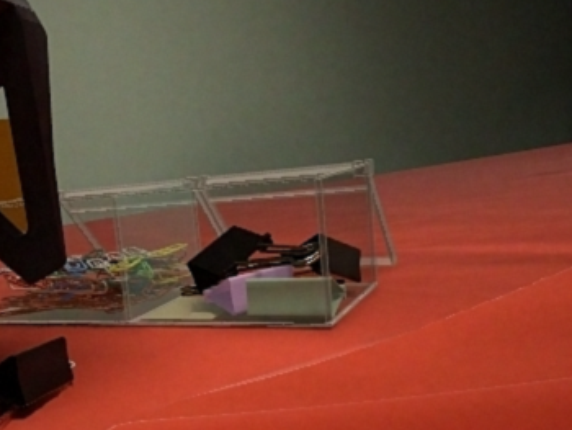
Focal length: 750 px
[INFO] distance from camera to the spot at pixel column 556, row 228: 43.4 cm
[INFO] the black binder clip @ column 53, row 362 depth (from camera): 20.5 cm
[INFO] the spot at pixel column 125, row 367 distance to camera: 22.7 cm
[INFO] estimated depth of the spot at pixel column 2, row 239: 22.3 cm
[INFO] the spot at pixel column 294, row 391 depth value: 18.4 cm
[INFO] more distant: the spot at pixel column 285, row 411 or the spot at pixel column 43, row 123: the spot at pixel column 43, row 123
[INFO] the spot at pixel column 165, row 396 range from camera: 19.6 cm
